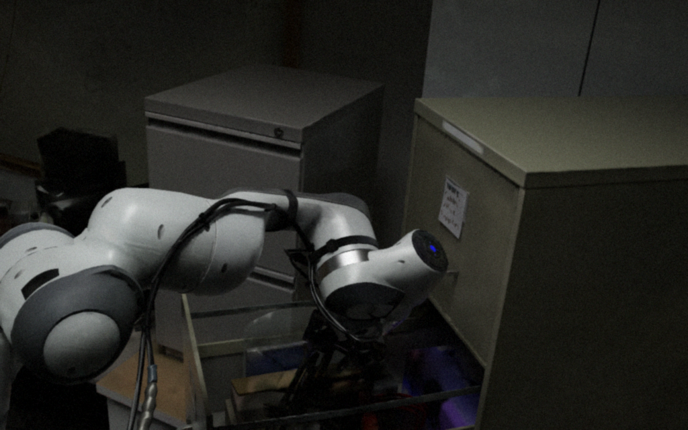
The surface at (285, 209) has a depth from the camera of 87.7 centimeters.
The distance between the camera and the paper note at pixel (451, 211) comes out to 112.9 centimeters.
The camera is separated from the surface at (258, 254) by 77.3 centimeters.
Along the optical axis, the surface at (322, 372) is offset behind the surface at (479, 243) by 21.7 centimeters.
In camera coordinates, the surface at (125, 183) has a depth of 254.6 centimeters.
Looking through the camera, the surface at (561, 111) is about 122.1 centimeters away.
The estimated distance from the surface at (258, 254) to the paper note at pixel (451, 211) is 45.6 centimeters.
